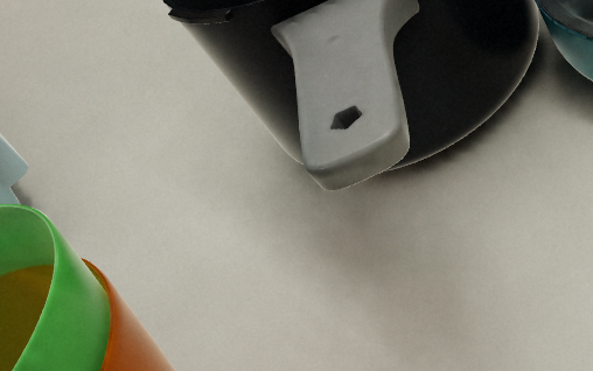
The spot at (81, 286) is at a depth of 16.1 centimetres.
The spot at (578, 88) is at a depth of 26.4 centimetres.
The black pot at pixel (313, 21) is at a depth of 22.3 centimetres.
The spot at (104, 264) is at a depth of 33.5 centimetres.
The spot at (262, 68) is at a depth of 25.3 centimetres.
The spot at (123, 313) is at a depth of 17.1 centimetres.
